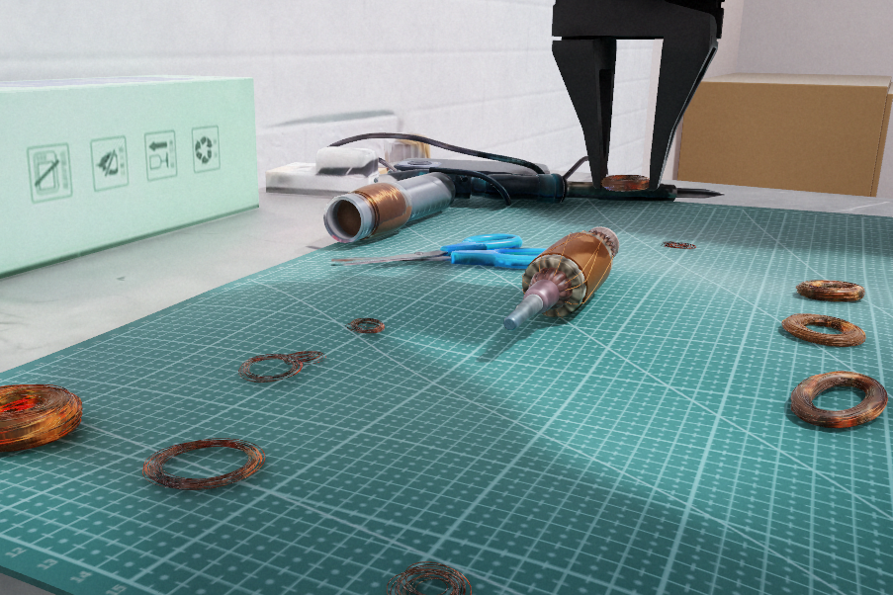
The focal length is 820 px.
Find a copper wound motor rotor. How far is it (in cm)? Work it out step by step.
Pixel: (567, 259)
Opposite edges: (536, 257), (583, 303)
Size in pixels = √((583 − 536)² + (303 − 257)²) = 66 px
Physical size ≈ 3.2 cm
Depth = focal length × physical size / size in pixels = 820 × 3.2 / 66 = 39.8 cm
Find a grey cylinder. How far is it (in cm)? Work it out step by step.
Pixel: (400, 207)
Opposite edges: (381, 181), (397, 229)
Size in pixels = √((397 − 381)² + (229 − 181)²) = 51 px
Physical size ≈ 3.5 cm
Depth = focal length × physical size / size in pixels = 820 × 3.5 / 51 = 56.3 cm
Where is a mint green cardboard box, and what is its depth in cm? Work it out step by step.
Pixel: (176, 167)
Opposite edges: (63, 79), (70, 258)
Size in pixels = √((70 − 63)² + (258 − 79)²) = 179 px
Physical size ≈ 12.3 cm
Depth = focal length × physical size / size in pixels = 820 × 12.3 / 179 = 56.3 cm
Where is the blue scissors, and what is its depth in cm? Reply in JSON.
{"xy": [472, 253], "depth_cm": 48.9}
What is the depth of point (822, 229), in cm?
59.5
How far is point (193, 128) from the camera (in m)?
0.615
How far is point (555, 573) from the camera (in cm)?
18.6
